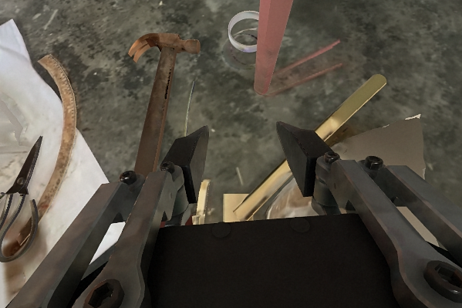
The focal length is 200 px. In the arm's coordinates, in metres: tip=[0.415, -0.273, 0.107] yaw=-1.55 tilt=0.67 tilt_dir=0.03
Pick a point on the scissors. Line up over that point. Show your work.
Scissors: at (28, 172)
Where the gripper would land: (241, 159)
Offset right in the image ~ -0.361 m
Offset up in the image ~ 0.000 m
Image right, in the arm's axes = (cos(yaw), sin(yaw)) = (cos(-1.55), sin(-1.55)) = (0.021, -1.000)
Image up, in the arm's axes = (-sin(yaw), cos(yaw)) = (1.000, 0.021)
Move = offset right * image right + offset up * image up = -0.361 * (0.021, -1.000) + 0.000 * (1.000, 0.021) = (-0.008, 0.361) m
Goal = tip + move = (0.415, -0.273) + (-0.008, 0.361) = (0.407, 0.088) m
Distance to move = sqrt((-0.008)**2 + 0.361**2) = 0.361 m
Lined up to begin with (within 0.02 m)? 0.361 >= 0.02, so no
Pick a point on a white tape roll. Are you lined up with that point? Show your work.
White tape roll: at (239, 16)
Where the gripper would land: (241, 159)
Offset right in the image ~ 0.013 m
Offset up in the image ~ 0.286 m
Image right, in the arm's axes = (cos(yaw), sin(yaw)) = (cos(-1.55), sin(-1.55)) = (0.021, -1.000)
Image up, in the arm's axes = (-sin(yaw), cos(yaw)) = (1.000, 0.021)
Move = offset right * image right + offset up * image up = 0.013 * (0.021, -1.000) + 0.286 * (1.000, 0.021) = (0.286, -0.007) m
Goal = tip + move = (0.415, -0.273) + (0.286, -0.007) = (0.701, -0.280) m
Distance to move = sqrt(0.286**2 + (-0.007)**2) = 0.286 m
Lined up (within 0.02 m)? 0.286 >= 0.02, so no
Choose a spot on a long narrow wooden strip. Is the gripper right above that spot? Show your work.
Long narrow wooden strip: at (360, 99)
Where the gripper would land: (241, 159)
Offset right in the image ~ 0.203 m
Offset up in the image ~ 0.086 m
Image right, in the arm's axes = (cos(yaw), sin(yaw)) = (cos(-1.55), sin(-1.55)) = (0.021, -1.000)
Image up, in the arm's axes = (-sin(yaw), cos(yaw)) = (1.000, 0.021)
Move = offset right * image right + offset up * image up = 0.203 * (0.021, -1.000) + 0.086 * (1.000, 0.021) = (0.090, -0.201) m
Goal = tip + move = (0.415, -0.273) + (0.090, -0.201) = (0.505, -0.474) m
Distance to move = sqrt(0.090**2 + (-0.201)**2) = 0.220 m
Lined up (within 0.02 m)? 0.220 >= 0.02, so no
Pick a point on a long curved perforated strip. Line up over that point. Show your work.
Long curved perforated strip: at (72, 114)
Where the gripper would land: (241, 159)
Offset right in the image ~ -0.306 m
Offset up in the image ~ 0.100 m
Image right, in the arm's axes = (cos(yaw), sin(yaw)) = (cos(-1.55), sin(-1.55)) = (0.021, -1.000)
Image up, in the arm's axes = (-sin(yaw), cos(yaw)) = (1.000, 0.021)
Move = offset right * image right + offset up * image up = -0.306 * (0.021, -1.000) + 0.100 * (1.000, 0.021) = (0.094, 0.308) m
Goal = tip + move = (0.415, -0.273) + (0.094, 0.308) = (0.509, 0.035) m
Distance to move = sqrt(0.094**2 + 0.308**2) = 0.322 m
Lined up to begin with (within 0.02 m)? 0.322 >= 0.02, so no
